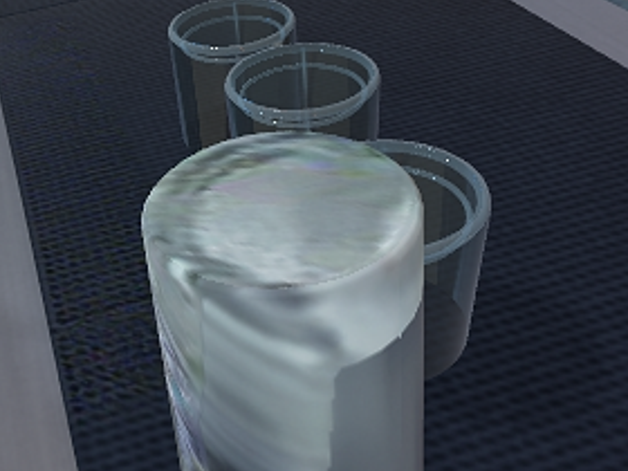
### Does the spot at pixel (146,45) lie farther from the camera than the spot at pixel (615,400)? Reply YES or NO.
YES.

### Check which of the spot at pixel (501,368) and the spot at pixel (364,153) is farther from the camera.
The spot at pixel (501,368).

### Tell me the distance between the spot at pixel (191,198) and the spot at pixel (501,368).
~196 millimetres.

